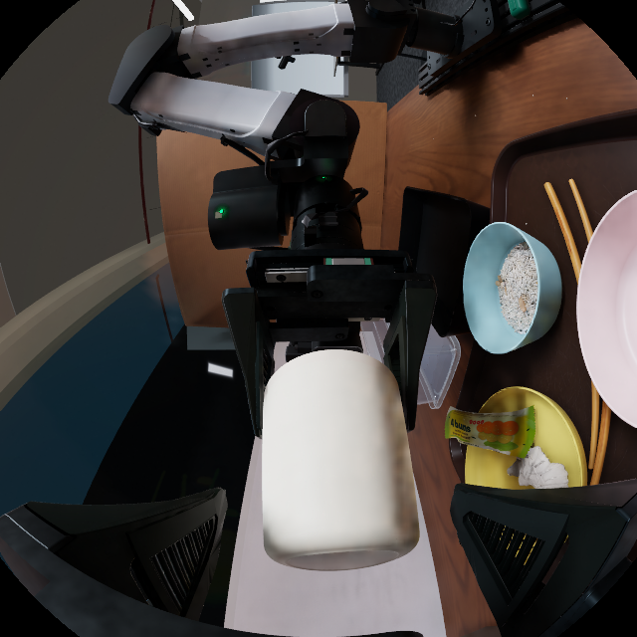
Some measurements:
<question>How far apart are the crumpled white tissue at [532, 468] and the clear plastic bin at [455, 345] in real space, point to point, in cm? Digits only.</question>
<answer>22.1</answer>
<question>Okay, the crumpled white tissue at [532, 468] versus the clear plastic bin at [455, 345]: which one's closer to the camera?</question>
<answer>crumpled white tissue</answer>
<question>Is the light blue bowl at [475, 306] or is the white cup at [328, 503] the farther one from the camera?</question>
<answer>light blue bowl</answer>
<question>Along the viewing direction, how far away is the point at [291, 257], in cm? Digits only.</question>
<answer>15.9</answer>
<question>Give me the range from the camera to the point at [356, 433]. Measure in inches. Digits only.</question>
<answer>3.6</answer>
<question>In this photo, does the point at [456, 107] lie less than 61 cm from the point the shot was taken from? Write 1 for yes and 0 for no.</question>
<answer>1</answer>
